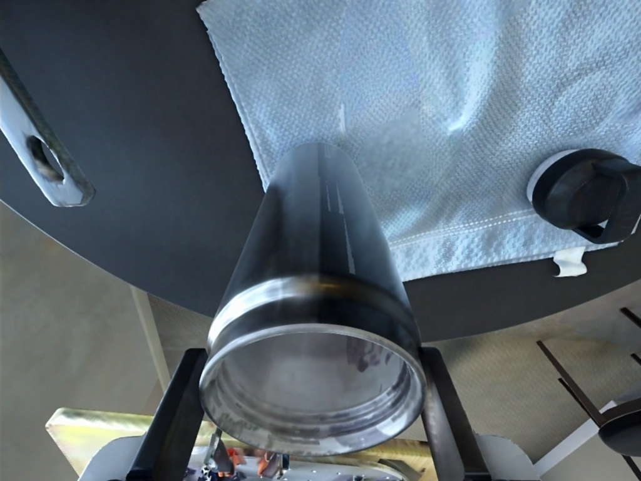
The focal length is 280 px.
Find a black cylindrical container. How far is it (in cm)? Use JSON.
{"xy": [278, 322], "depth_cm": 7.6}
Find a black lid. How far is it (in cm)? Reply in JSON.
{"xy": [581, 203], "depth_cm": 26.0}
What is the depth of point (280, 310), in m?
0.080
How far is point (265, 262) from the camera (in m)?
0.098
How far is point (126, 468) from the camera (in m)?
0.071
